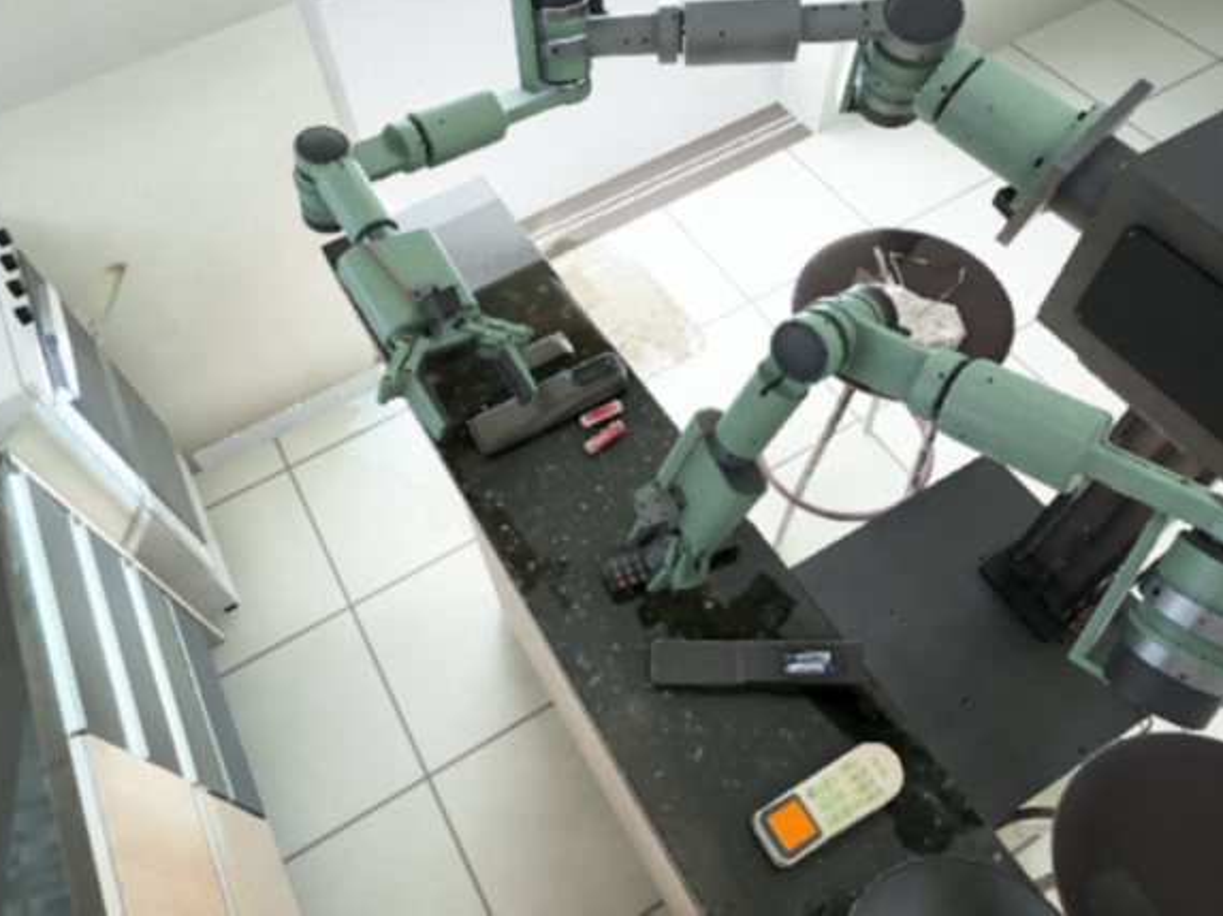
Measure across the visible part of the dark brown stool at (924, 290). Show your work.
Actual size ≈ 37.4 cm
Opposite edges: (807, 260), (1013, 314)
Size in the image = sqrt((1013 - 807)^2 + (314 - 260)^2) = 213 px
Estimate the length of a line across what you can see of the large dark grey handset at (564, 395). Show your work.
Actual size ≈ 19.8 cm
Opposite edges: (476, 440), (623, 366)
Size in the image = sqrt((623 - 476)^2 + (440 - 366)^2) = 165 px
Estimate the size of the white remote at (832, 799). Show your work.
Actual size ≈ 14.7 cm
Opposite edges: (764, 844), (898, 757)
Size in the image = sqrt((898 - 764)^2 + (844 - 757)^2) = 160 px
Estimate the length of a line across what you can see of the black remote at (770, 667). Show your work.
Actual size ≈ 20.9 cm
Opposite edges: (650, 667), (866, 667)
Size in the image = 866 - 650 = 216 px
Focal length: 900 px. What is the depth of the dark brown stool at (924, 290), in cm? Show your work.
Distance = focal length * actual size / size in the image = 900 * 37.4 / 213 = 158.0 cm
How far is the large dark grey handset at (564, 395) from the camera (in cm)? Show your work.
Distance = focal length * actual size / size in the image = 900 * 19.8 / 165 = 108.0 cm
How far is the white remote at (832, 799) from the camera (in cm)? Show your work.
Distance = focal length * actual size / size in the image = 900 * 14.7 / 160 = 82.7 cm
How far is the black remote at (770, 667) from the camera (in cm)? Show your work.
Distance = focal length * actual size / size in the image = 900 * 20.9 / 216 = 87.1 cm
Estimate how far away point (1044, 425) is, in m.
0.603
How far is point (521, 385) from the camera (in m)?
0.794
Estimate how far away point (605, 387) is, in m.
1.086
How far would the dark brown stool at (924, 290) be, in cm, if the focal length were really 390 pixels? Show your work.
Distance = focal length * actual size / size in the image = 390 * 37.4 / 213 = 68.5 cm
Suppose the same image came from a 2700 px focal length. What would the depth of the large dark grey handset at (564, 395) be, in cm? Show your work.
Distance = focal length * actual size / size in the image = 2700 * 19.8 / 165 = 324.0 cm
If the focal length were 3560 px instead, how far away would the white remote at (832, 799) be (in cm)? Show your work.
Distance = focal length * actual size / size in the image = 3560 * 14.7 / 160 = 327.1 cm
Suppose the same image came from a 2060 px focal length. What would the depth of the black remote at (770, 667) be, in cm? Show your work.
Distance = focal length * actual size / size in the image = 2060 * 20.9 / 216 = 199.3 cm
